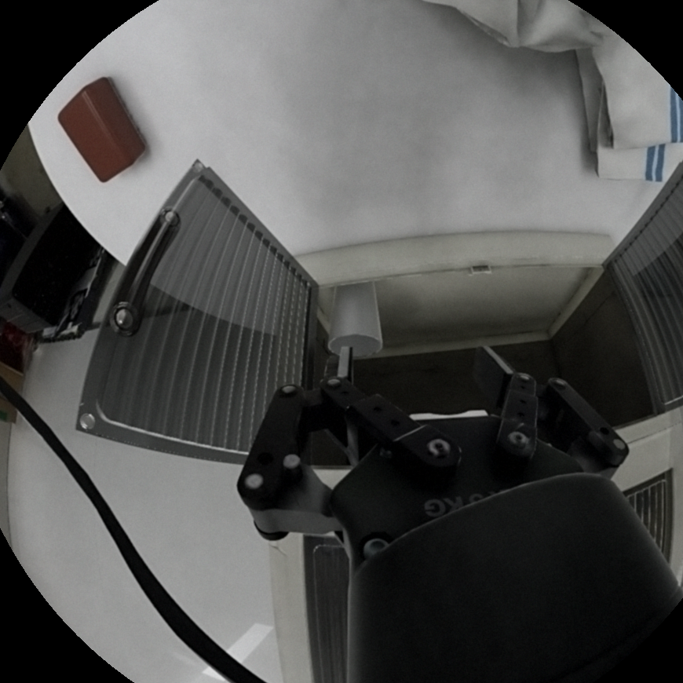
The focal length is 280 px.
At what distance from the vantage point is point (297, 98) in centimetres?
16.5

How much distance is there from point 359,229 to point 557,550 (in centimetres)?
32.4

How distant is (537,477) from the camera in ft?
0.201

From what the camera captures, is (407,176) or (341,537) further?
(407,176)

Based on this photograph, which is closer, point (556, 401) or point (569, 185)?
point (556, 401)

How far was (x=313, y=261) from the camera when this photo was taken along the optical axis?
1.087ft

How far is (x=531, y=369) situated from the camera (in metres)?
0.465

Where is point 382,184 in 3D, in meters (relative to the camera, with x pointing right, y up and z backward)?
(0.038, 0.157, -0.246)

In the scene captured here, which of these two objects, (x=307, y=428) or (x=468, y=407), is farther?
(x=468, y=407)

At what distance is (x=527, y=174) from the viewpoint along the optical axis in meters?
0.206

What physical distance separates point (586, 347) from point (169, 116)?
0.633 m

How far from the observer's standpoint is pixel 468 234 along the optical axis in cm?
29.2

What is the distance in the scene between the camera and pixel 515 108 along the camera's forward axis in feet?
0.480

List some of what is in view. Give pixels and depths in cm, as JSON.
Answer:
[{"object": "reddish-brown block", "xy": [129, 144], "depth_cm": 15.5}]

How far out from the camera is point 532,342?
1.594ft

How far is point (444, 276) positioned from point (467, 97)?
24.5cm

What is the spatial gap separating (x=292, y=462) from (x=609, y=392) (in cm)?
46.3

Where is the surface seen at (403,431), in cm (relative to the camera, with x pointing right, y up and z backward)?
(1.8, -2.7, -7.9)
